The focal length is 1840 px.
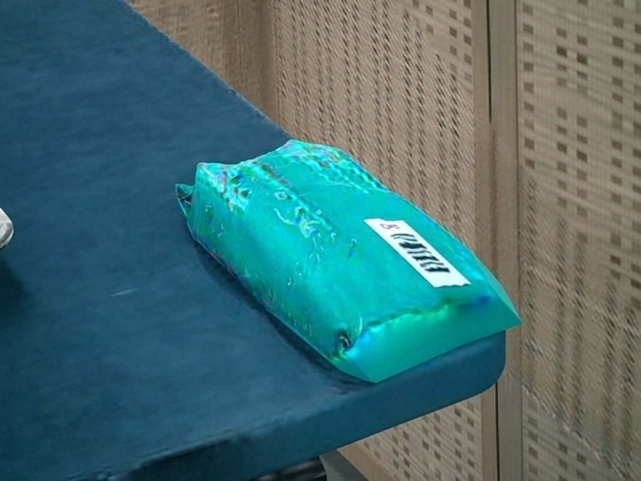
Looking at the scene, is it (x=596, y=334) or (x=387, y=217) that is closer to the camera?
(x=387, y=217)

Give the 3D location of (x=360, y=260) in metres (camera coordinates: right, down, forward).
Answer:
(0.019, 0.010, 0.866)

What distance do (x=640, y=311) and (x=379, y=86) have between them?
37.9 cm

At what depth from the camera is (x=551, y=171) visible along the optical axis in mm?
1528

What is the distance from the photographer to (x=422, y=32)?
5.380ft

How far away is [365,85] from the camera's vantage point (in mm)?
1767

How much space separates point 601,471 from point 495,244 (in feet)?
0.72

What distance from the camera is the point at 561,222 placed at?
1538 mm

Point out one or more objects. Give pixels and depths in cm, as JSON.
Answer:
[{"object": "teal wipes pack", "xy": [384, 297], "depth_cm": 86.0}]

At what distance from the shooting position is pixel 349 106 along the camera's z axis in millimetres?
1809

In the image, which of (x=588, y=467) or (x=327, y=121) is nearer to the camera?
(x=588, y=467)

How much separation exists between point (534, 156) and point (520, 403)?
250 mm

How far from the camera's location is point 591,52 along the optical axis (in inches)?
56.75

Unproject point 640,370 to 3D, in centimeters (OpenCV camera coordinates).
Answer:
(26.4, 10.7, 151.8)

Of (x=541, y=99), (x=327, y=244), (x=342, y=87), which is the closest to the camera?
(x=327, y=244)

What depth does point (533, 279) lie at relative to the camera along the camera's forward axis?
5.232 feet

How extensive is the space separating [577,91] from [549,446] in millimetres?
356

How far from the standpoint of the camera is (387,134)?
1.75 metres
